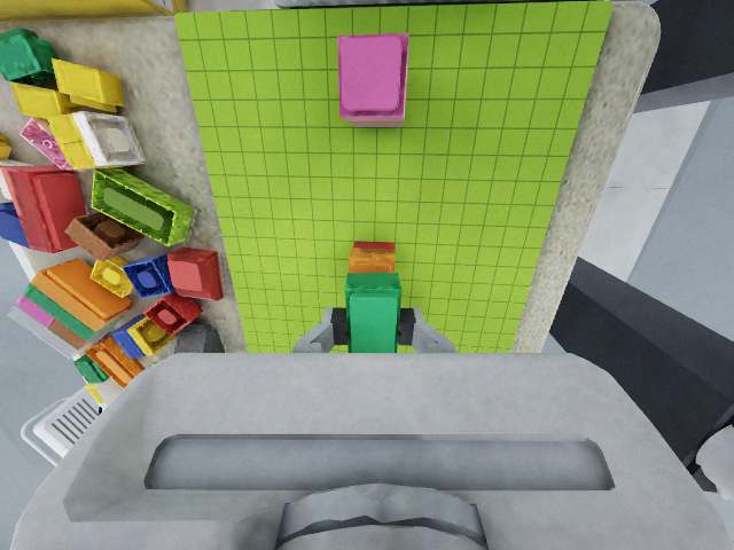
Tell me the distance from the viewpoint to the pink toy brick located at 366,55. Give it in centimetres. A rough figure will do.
Its depth is about 12 cm.
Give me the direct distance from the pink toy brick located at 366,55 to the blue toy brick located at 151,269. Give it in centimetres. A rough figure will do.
About 24 cm apart.
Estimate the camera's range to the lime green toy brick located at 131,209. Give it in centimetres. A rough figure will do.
Roughly 20 cm.
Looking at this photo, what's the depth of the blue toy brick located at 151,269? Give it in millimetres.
Maybe 231 mm.
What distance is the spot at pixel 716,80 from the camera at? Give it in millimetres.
About 371 mm from the camera.
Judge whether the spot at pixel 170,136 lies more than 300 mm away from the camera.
No.
